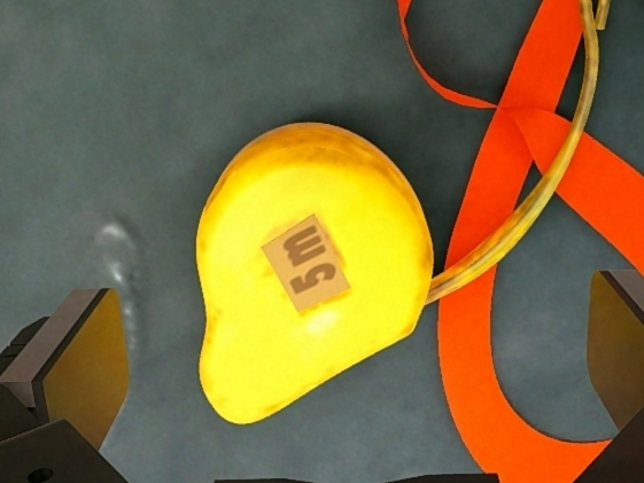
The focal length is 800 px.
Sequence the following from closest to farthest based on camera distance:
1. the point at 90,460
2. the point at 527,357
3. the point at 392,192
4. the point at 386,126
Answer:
the point at 90,460
the point at 392,192
the point at 386,126
the point at 527,357

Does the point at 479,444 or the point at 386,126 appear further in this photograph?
the point at 479,444

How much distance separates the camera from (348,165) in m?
0.225

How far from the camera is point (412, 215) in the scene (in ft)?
0.756

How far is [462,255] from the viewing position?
0.865ft

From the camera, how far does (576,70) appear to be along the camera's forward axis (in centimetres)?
24.5

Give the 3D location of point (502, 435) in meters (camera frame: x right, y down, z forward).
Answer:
(0.064, 0.069, 0.286)

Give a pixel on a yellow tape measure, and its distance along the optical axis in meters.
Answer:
(271,282), 0.234 meters

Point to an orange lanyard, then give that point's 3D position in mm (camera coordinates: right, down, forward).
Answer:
(510, 156), at (59, -27, 252)

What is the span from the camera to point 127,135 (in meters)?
0.256

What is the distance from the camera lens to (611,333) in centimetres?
13.3

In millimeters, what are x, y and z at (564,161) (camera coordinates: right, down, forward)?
(75, -25, 247)

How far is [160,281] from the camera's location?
272 millimetres

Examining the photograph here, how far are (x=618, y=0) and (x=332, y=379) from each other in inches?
6.04

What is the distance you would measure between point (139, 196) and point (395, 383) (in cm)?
10.9

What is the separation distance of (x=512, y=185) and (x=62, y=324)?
0.544ft

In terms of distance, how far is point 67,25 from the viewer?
0.245 meters

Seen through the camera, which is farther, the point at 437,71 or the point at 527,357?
the point at 527,357

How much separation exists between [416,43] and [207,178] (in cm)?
7.9
